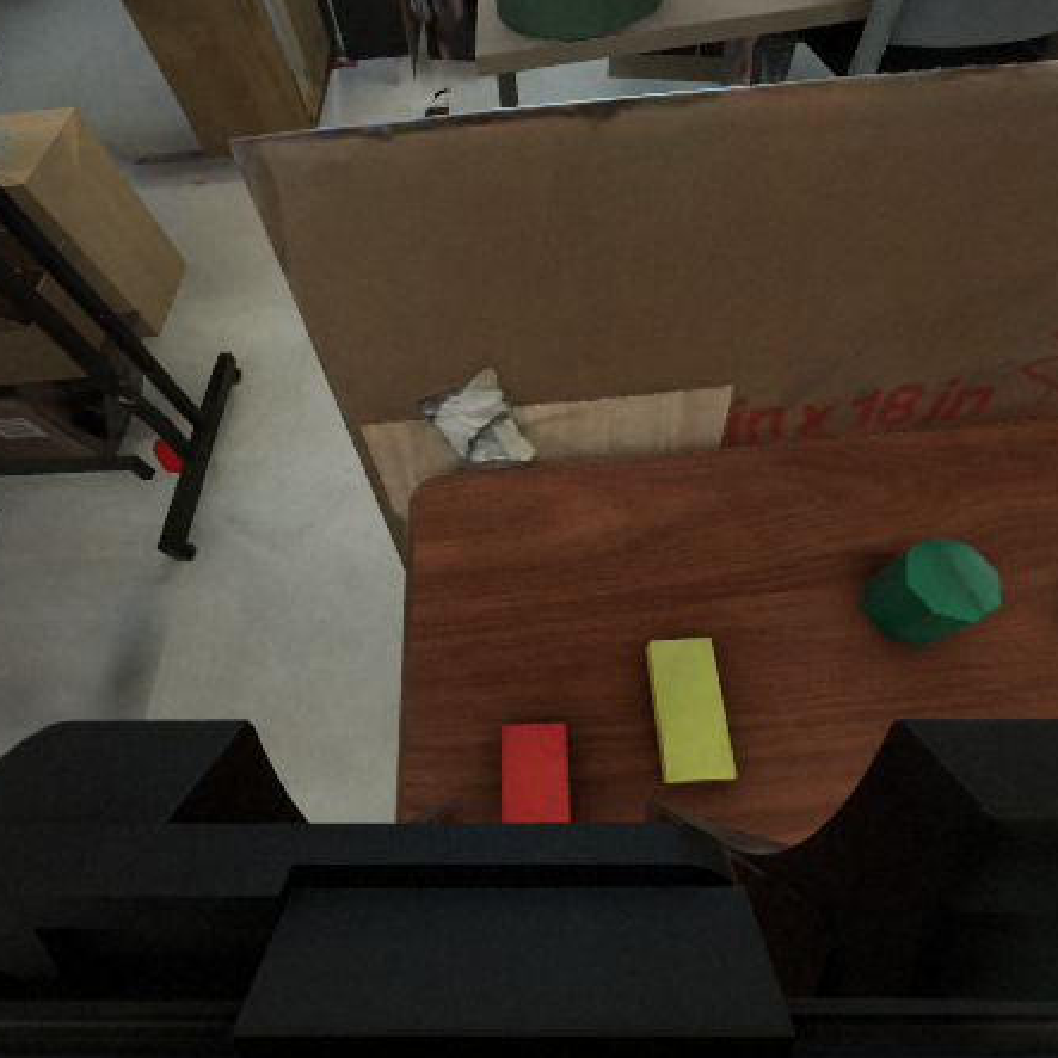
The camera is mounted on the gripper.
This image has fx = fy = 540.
the red block at 533,794/the crumpled white wrapper at 486,404 farther from lens - The crumpled white wrapper
width across the yellow block at 681,724 - 1.2 in
the yellow block at 681,724 length estimate - 2.3 in
